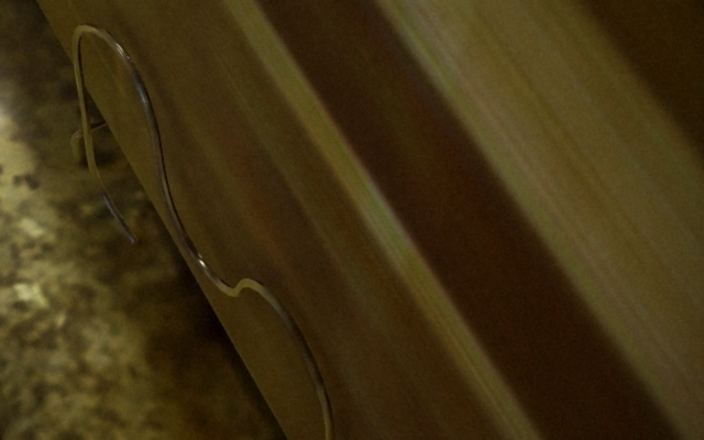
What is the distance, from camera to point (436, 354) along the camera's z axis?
276 mm

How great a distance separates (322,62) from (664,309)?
0.099 meters

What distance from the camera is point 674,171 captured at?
6.62 inches

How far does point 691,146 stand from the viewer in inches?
6.41

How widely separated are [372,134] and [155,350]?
9.16 inches

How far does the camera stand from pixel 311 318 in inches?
13.73

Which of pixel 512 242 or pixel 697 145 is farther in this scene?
pixel 512 242

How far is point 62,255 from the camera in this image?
1.580ft

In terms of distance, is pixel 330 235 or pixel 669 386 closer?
pixel 669 386

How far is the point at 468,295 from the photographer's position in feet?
0.809

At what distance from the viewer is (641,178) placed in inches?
6.93

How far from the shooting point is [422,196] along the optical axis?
0.246 meters

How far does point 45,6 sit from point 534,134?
0.329 meters

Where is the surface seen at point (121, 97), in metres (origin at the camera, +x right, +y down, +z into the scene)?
(-0.073, -0.039, 0.441)

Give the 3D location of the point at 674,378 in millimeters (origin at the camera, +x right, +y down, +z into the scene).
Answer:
(44, 22, 191)

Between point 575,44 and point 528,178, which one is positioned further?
point 528,178

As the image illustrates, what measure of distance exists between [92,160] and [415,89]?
26.2 cm
